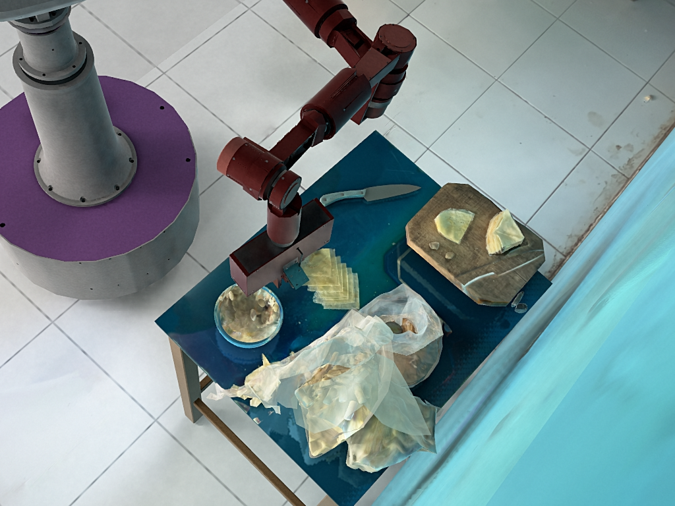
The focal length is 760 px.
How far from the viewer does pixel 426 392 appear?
135.7 centimetres

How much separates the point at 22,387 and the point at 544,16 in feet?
7.136

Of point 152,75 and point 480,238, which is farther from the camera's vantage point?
point 152,75

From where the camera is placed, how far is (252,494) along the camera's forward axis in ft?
6.455

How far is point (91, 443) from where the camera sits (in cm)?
196.7

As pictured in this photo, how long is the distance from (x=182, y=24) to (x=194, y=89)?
0.273 metres

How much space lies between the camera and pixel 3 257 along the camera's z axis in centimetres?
214.7

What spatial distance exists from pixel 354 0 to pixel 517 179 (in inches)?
34.66

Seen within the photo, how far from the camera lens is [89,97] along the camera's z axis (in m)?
1.630

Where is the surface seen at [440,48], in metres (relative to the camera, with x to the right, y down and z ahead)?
(0.362, -0.723, 2.680)

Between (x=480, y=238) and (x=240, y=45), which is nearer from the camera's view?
(x=480, y=238)

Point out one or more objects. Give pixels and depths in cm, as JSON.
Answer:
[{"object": "wooden cutting board", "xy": [498, 271], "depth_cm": 141.6}, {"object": "kitchen knife", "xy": [326, 198], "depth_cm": 148.2}]

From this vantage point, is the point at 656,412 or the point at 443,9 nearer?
the point at 656,412

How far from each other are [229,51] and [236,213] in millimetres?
618

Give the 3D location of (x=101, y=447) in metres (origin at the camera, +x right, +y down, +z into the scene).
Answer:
(-0.613, 0.504, 1.967)

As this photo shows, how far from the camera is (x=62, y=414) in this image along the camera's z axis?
1.988 m

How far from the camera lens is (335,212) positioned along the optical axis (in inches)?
58.49

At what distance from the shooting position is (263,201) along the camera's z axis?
2331 millimetres
